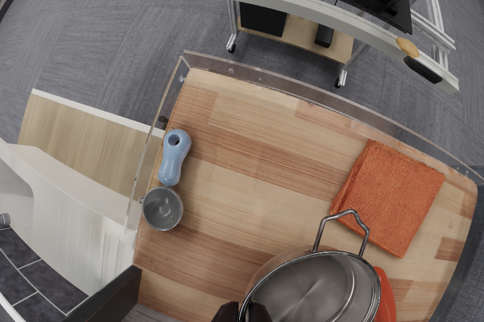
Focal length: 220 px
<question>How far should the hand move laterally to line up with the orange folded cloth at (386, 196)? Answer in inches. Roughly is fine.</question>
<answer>5 to the right</answer>
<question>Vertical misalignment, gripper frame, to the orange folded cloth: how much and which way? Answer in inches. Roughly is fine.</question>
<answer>3 up</answer>
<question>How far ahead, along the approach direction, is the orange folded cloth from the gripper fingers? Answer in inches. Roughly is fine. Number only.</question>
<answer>2</answer>
